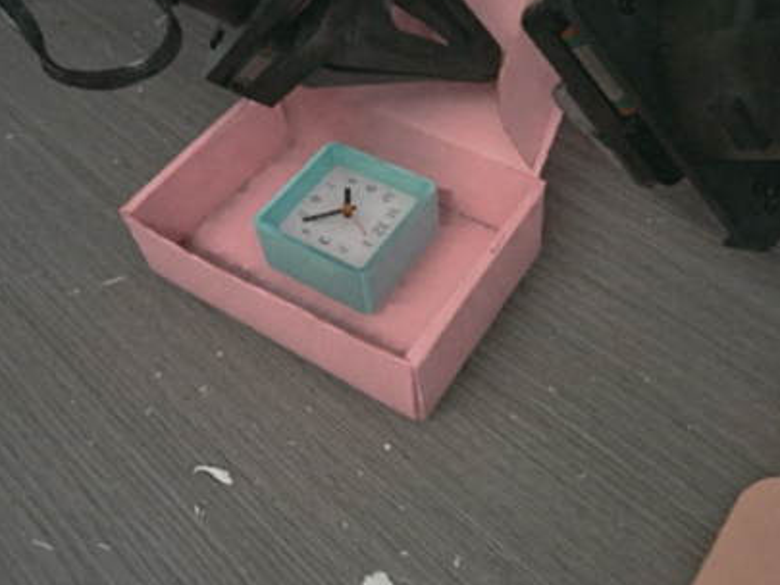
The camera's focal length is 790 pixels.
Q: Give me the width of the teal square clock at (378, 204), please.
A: 6.7 cm
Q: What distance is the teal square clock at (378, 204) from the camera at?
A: 35.1 cm
